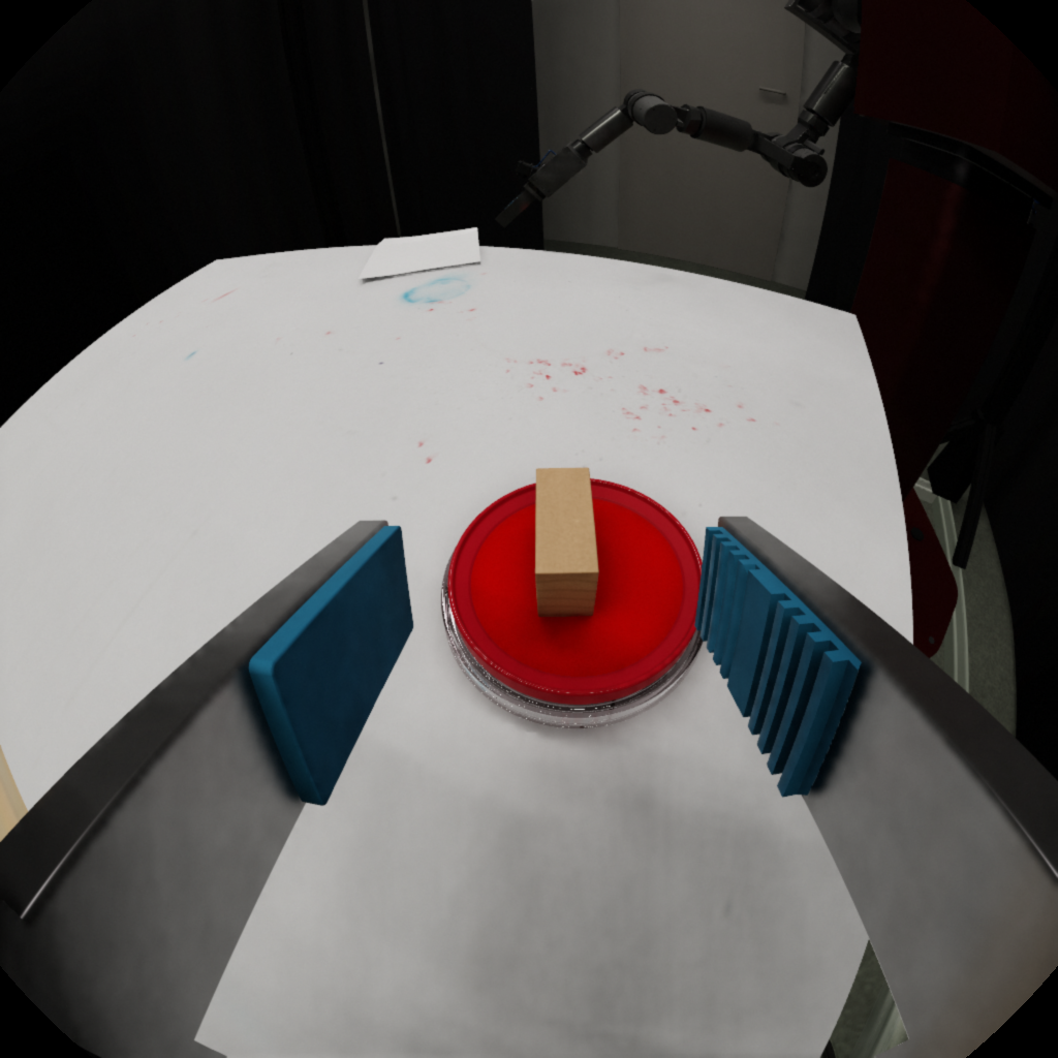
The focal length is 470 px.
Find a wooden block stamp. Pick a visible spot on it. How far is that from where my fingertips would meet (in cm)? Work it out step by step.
Where the fingertips would meet: pixel (554, 578), depth ~ 8.6 cm
Wooden block stamp: pixel (569, 567), depth ~ 10.9 cm
Ahead = object depth - fingertip depth = 10.9 - 8.6 = 2.3 cm
Right of the fingertips ~ 0.5 cm
Down from the fingertips ~ 0.0 cm
Total distance = sqrt(ahead**2 + right**2 + down**2) = sqrt(2.3**2 + 0.5**2 + 0.0**2) = 2.4 cm
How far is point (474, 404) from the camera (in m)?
0.214
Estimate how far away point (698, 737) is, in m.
0.115
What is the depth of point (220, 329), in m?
0.323
